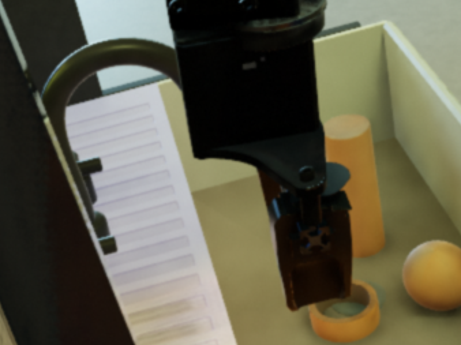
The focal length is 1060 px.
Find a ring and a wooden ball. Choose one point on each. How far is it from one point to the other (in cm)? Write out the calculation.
Ring: pixel (345, 332), depth ≈ 61.1 cm
Wooden ball: pixel (452, 281), depth ≈ 59.5 cm
Gap across the image ≈ 6.4 cm
Depth gap = 61.1 - 59.5 = 1.6 cm
Distance = √(gap across the image² + depth gap²) = √(6.4² + 1.6²) = 6.6 cm
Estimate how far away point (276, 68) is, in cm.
36.7
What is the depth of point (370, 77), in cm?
74.9
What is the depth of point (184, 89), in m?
0.370
